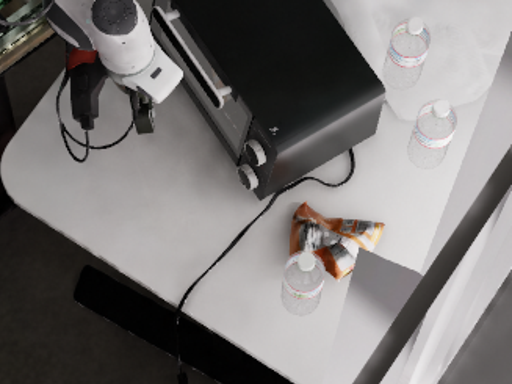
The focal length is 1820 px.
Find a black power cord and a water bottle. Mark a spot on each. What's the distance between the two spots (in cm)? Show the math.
Black power cord: at (237, 239), depth: about 292.5 cm
Water bottle: at (302, 286), depth: about 278.1 cm
Gap across the image: about 11.5 cm
Depth gap = 292.5 - 278.1 = 14.4 cm
Distance = sqrt(gap across the image^2 + depth gap^2) = sqrt(11.5^2 + 14.4^2) = 18.4 cm
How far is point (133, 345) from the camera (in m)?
3.697
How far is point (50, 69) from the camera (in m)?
3.912
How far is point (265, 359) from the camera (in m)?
2.907
